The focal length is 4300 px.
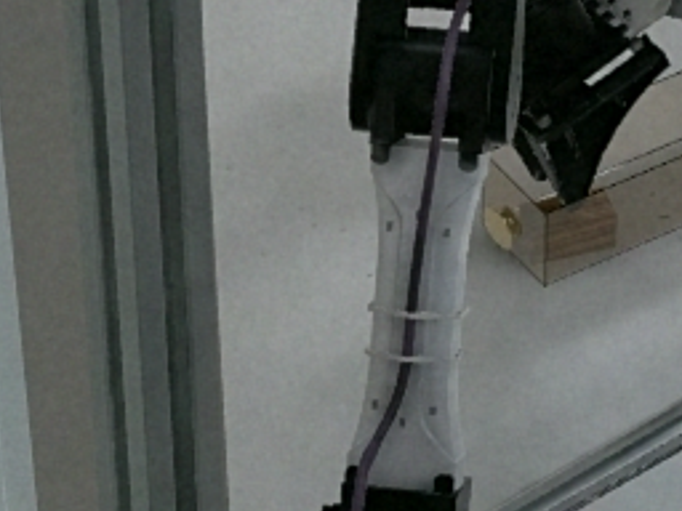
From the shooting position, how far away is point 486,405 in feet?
8.89

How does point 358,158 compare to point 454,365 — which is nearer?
point 454,365

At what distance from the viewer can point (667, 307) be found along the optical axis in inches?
109.28

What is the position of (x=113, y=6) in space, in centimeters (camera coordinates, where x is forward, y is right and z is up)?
(164.1, -8.7, 9.5)

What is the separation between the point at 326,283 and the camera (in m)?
2.80

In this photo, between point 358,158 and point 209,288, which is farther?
point 358,158

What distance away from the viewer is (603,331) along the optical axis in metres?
2.76

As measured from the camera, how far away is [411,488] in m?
2.43

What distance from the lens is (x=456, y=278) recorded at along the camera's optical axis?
242.5 centimetres

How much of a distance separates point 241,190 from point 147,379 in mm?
1108

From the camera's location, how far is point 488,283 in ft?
9.18

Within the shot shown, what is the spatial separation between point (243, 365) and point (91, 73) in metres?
1.07

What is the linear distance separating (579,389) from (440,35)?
38.2 cm

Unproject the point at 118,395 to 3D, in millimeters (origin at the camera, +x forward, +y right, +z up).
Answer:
(1810, -93, -59)

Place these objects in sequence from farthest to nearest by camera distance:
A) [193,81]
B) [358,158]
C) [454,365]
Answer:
[358,158], [454,365], [193,81]

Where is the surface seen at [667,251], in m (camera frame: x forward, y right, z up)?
(2.817, 0.214, 0.002)

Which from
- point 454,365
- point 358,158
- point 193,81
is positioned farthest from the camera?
point 358,158

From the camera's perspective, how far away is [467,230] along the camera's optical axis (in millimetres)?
2435

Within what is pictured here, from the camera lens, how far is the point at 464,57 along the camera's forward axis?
240.1cm

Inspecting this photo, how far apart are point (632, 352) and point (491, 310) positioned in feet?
0.33

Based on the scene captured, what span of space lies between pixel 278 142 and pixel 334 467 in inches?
12.51

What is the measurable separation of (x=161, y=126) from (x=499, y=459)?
3.269ft
